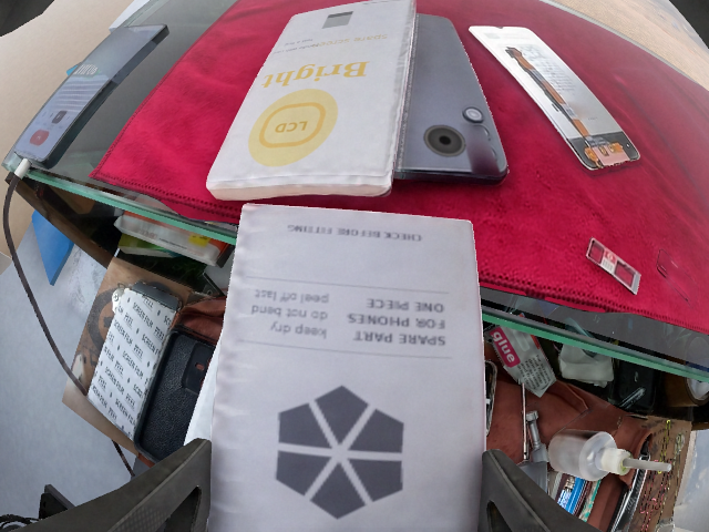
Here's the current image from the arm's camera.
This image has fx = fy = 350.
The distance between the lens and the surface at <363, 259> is 11 centimeters.
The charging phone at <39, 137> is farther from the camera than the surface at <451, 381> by 10 centimeters.
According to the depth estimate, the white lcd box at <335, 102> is 17 centimeters from the camera.
